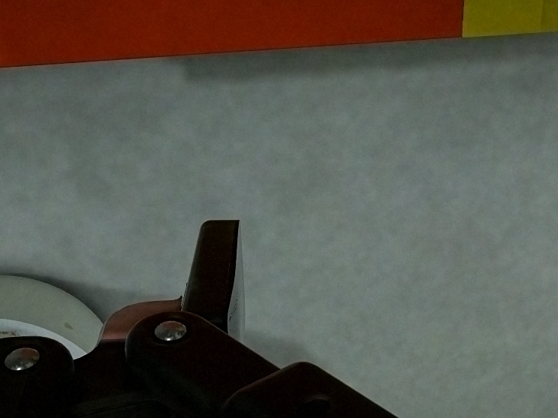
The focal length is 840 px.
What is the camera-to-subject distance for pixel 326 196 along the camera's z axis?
0.944 feet

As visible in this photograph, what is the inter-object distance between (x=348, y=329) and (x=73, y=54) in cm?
14.9

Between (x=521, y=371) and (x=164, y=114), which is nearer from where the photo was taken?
(x=164, y=114)

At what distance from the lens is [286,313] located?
0.304 m

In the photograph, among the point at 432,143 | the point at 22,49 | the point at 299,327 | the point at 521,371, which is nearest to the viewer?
the point at 22,49

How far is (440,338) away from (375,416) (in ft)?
0.777

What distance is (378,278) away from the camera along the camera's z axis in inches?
11.96

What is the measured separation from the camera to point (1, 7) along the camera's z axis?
0.208 metres

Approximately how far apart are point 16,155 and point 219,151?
6.3 centimetres

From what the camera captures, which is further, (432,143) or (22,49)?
(432,143)

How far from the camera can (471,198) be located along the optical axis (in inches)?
11.68

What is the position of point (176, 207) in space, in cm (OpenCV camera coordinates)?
(-3.4, 0.0, 28.1)

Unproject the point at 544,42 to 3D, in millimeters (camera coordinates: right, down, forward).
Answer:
(89, -56, 278)

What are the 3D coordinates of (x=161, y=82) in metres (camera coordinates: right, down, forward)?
(-0.037, -0.039, 0.264)

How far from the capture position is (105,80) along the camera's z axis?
26.1 centimetres

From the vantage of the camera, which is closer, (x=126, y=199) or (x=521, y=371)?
(x=126, y=199)

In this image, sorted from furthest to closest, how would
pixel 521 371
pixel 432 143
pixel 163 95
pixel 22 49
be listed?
1. pixel 521 371
2. pixel 432 143
3. pixel 163 95
4. pixel 22 49

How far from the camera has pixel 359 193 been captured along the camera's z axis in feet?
0.949

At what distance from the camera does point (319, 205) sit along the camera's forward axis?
0.947 feet

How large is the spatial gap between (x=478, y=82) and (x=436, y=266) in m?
0.069

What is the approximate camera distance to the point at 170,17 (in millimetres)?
215

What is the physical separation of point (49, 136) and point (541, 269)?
183 mm

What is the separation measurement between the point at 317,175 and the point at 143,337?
17.7 centimetres
